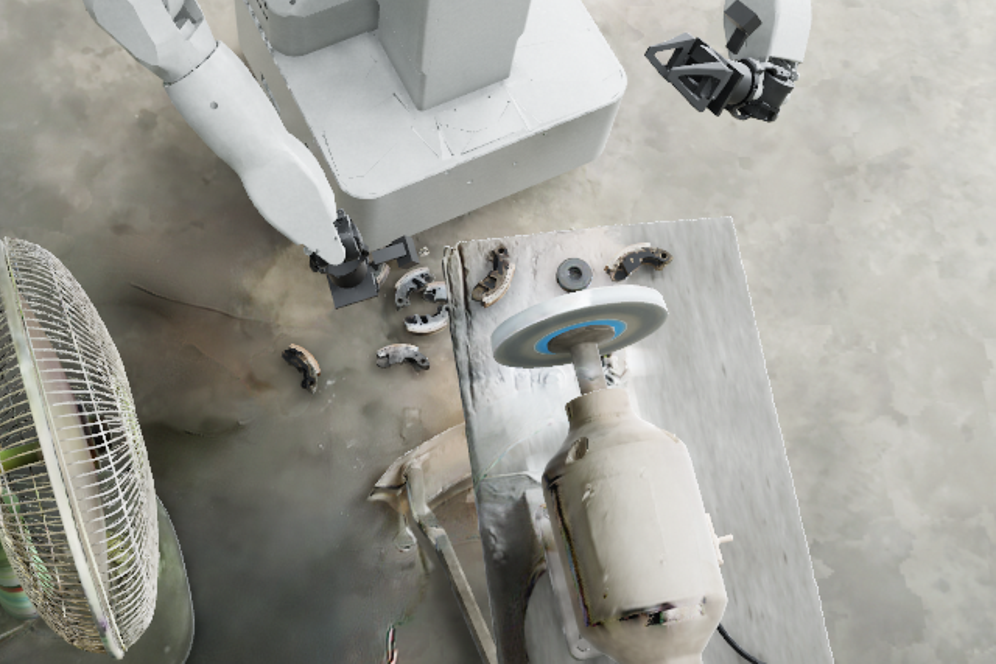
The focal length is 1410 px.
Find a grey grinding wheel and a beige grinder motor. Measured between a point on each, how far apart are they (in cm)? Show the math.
Grey grinding wheel: pixel (592, 336), depth: about 159.9 cm
Beige grinder motor: pixel (654, 538), depth: about 146.4 cm
Gap in the image plane: about 21.5 cm
Depth gap = 159.9 - 146.4 = 13.5 cm
Straight-line distance = sqrt(gap in the image plane^2 + depth gap^2) = sqrt(21.5^2 + 13.5^2) = 25.4 cm
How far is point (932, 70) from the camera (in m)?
2.545
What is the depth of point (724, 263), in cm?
184.0
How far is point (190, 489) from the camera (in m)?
2.186
